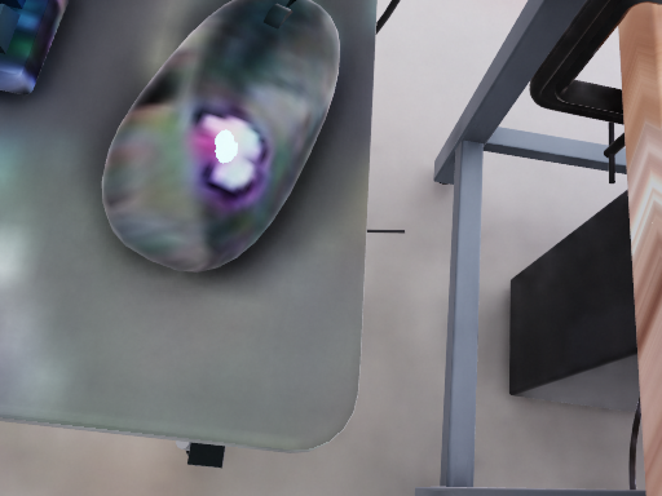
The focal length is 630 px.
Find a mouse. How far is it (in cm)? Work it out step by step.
Position in the image: (238, 110)
Edge pixels: (150, 82), (301, 172)
Size in the image = sqrt((301 - 150)^2 + (172 - 82)^2) = 176 px
True size ≈ 5.9 cm
Depth = focal length * true size / size in the image = 630 * 5.9 / 176 = 21.1 cm
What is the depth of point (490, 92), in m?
0.971
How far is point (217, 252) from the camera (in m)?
0.209
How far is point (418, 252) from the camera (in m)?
1.217
